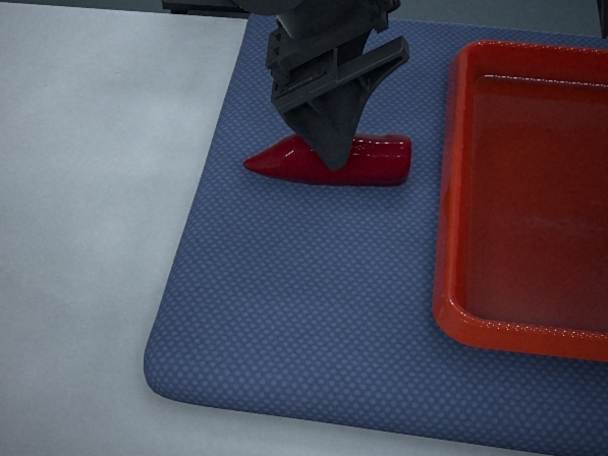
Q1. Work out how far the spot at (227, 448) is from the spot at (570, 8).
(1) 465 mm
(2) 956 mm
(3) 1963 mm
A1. (3) 1963 mm

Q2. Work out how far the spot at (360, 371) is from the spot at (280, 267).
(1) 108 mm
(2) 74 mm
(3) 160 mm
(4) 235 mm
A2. (1) 108 mm

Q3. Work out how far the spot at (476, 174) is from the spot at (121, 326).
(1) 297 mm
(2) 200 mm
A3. (1) 297 mm

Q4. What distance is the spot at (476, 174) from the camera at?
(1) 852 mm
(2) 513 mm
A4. (1) 852 mm

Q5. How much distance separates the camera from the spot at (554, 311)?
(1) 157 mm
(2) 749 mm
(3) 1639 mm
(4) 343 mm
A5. (2) 749 mm

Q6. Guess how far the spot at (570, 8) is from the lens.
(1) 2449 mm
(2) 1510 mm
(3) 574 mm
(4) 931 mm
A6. (1) 2449 mm

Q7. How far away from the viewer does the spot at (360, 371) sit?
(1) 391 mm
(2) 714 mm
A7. (2) 714 mm

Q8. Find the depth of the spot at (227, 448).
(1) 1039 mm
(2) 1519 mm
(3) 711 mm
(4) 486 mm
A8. (3) 711 mm

